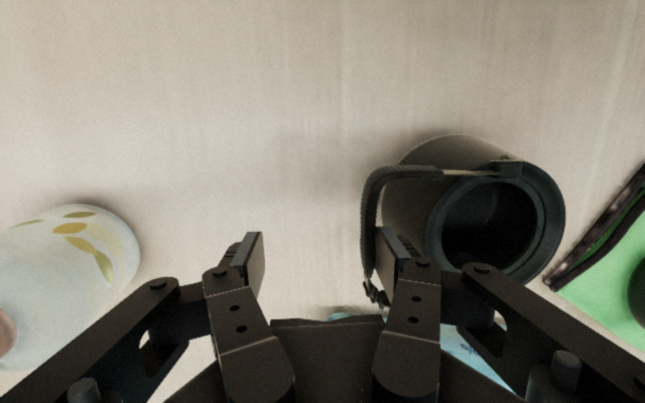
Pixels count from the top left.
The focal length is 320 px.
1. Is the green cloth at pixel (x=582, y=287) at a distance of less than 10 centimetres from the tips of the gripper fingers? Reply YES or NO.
NO
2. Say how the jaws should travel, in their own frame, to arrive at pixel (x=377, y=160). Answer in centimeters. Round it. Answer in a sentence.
You'd move 4 centimetres to the right, 3 centimetres up and 7 centimetres forward.
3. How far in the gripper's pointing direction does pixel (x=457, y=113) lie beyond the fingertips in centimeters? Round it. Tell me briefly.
Approx. 7 centimetres.
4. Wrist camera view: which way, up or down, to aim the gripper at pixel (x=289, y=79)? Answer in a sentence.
It's up.
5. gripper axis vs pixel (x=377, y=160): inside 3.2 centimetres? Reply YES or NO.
NO
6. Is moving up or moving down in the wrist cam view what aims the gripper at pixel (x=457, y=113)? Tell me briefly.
Up, toward pixel (x=457, y=113).
